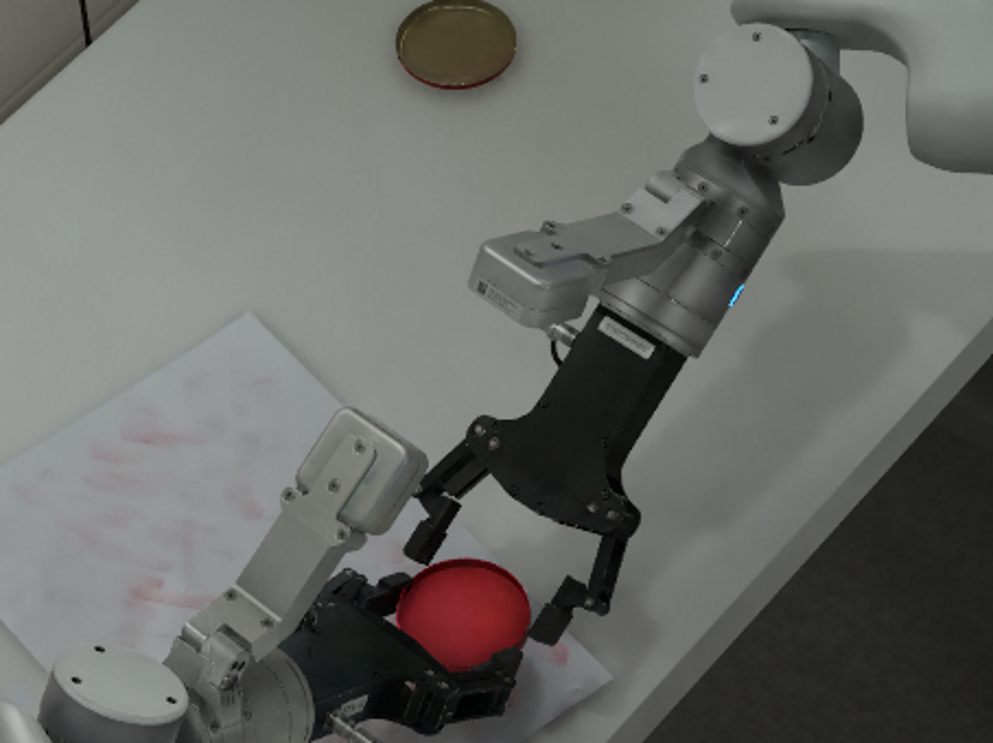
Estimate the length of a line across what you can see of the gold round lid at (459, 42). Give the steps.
Actual size ≈ 6.5 cm
Opposite edges: (396, 42), (515, 42)
Size in the image = 515 − 396 = 119 px
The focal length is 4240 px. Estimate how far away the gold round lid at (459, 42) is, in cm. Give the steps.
Depth = focal length × actual size ÷ size in the image = 4240 × 6.5 ÷ 119 = 231.6 cm
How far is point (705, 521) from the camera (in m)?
2.11
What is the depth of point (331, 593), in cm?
195.5
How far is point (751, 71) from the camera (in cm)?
194.3
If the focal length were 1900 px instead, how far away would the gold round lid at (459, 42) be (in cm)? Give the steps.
Depth = focal length × actual size ÷ size in the image = 1900 × 6.5 ÷ 119 = 103.8 cm
